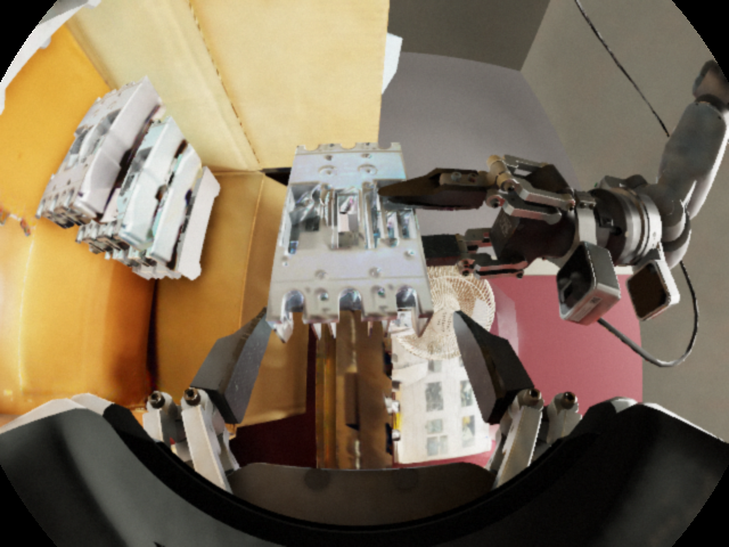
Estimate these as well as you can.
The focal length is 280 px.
Operator: Find the difference in distance from the camera, the surface at 396,253 versus the surface at 524,385.
Robot: 0.061 m.
Operator: Please tell me the depth of the surface at 144,354 as seen from the camera.
Robot: 0.256 m.
Operator: Give me the range from the camera to the surface at 85,266.
Robot: 0.175 m.
Operator: how far away is the surface at 280,353 from the surface at 377,394
Robot: 0.124 m.
